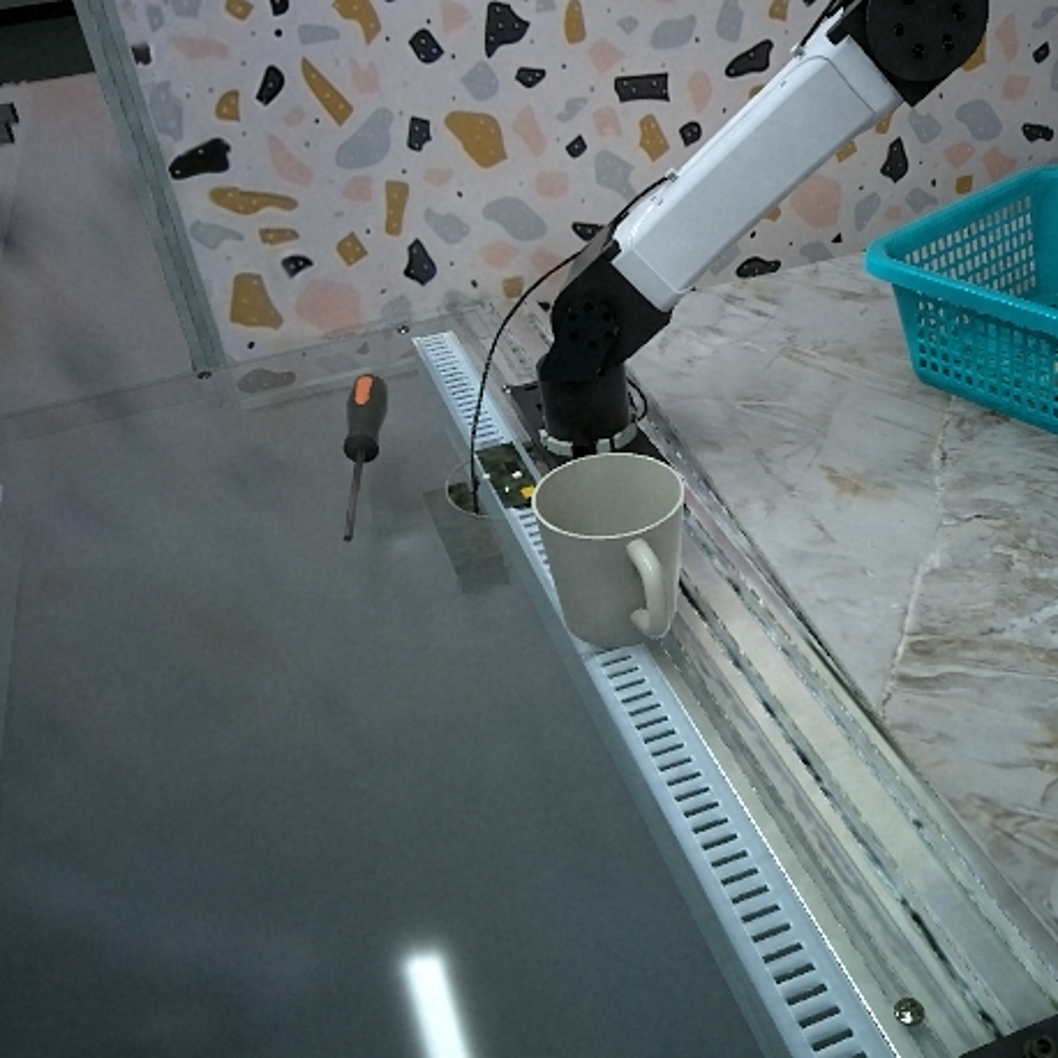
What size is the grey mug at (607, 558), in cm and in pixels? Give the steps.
Physical size ≈ 11.4 cm
Opposite edges: (607, 452), (607, 646)
Size in the image = 646 - 452 = 194 px
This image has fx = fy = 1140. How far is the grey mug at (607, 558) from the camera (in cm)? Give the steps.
Distance = focal length × physical size / size in the image = 1140 × 11.4 / 194 = 67.0 cm
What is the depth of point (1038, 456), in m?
0.80
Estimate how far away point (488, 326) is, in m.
1.04
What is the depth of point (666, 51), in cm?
102.5
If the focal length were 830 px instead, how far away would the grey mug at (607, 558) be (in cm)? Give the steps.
Distance = focal length × physical size / size in the image = 830 × 11.4 / 194 = 48.8 cm
